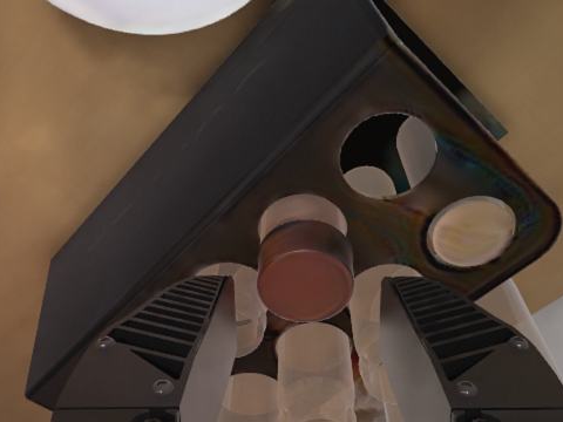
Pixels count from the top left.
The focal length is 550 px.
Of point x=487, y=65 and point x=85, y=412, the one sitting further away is point x=487, y=65.
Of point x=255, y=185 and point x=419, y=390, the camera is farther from point x=255, y=185.
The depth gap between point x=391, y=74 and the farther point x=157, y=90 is 9.0 centimeters.
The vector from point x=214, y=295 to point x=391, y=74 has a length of 8.0 centimeters.
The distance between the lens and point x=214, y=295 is 13.9 centimeters.
